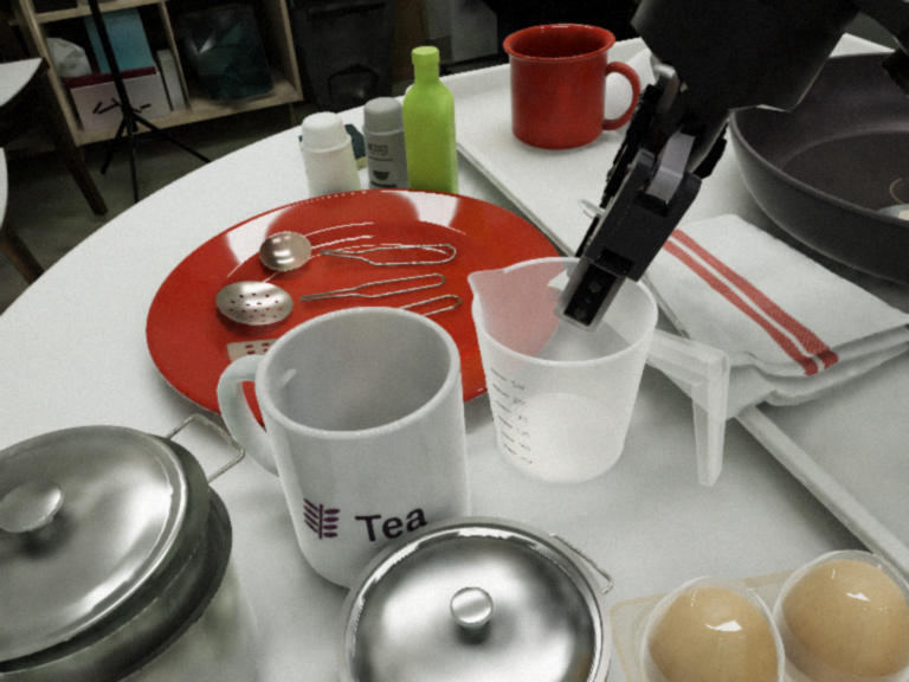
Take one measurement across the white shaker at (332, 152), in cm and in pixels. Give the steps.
Real size ~ 3.7 cm
Opposite edges: (303, 157), (352, 149)
Size in the image = sqrt((352 - 303)**2 + (157 - 149)**2) = 50 px
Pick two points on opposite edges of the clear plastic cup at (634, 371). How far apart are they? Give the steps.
Real size ~ 10.4 cm
Opposite edges: (484, 369), (729, 373)
Size in the image = sqrt((729 - 484)**2 + (373 - 369)**2) = 245 px
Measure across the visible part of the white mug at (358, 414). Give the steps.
Real size ~ 10.0 cm
Opposite edges: (303, 323), (425, 525)
Size in the image = sqrt((425 - 303)**2 + (525 - 323)**2) = 236 px
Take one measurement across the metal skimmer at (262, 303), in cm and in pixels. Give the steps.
Real size ~ 4.7 cm
Opposite edges: (216, 303), (293, 303)
Size in the image = 293 - 216 = 77 px
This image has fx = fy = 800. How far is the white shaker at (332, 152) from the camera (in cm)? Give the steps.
Depth = focal length * real size / size in the image = 800 * 3.7 / 50 = 59.2 cm
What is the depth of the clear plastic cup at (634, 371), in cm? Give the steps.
Depth = focal length * real size / size in the image = 800 * 10.4 / 245 = 34.0 cm
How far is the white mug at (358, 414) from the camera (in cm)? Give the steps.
Depth = focal length * real size / size in the image = 800 * 10.0 / 236 = 33.9 cm
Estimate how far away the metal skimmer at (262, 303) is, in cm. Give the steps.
Depth = focal length * real size / size in the image = 800 * 4.7 / 77 = 48.8 cm
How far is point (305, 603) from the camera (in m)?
0.34
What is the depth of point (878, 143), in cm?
64.3
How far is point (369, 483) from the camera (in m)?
0.30
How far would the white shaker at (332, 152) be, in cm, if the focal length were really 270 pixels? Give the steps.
Depth = focal length * real size / size in the image = 270 * 3.7 / 50 = 20.0 cm
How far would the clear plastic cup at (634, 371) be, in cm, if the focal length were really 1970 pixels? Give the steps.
Depth = focal length * real size / size in the image = 1970 * 10.4 / 245 = 83.6 cm
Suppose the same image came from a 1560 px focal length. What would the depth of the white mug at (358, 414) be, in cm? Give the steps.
Depth = focal length * real size / size in the image = 1560 * 10.0 / 236 = 66.1 cm
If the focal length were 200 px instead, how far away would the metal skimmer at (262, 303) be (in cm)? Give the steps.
Depth = focal length * real size / size in the image = 200 * 4.7 / 77 = 12.2 cm
